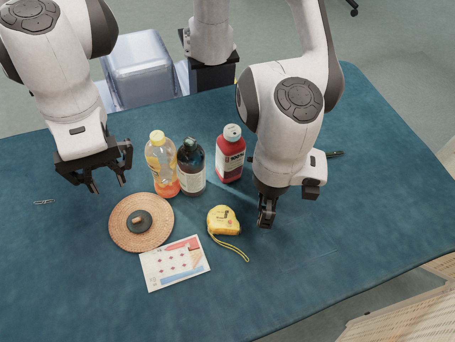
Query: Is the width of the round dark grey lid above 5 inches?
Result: no
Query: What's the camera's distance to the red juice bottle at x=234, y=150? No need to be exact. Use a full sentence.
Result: The picture puts the red juice bottle at x=234, y=150 at a depth of 29 inches.
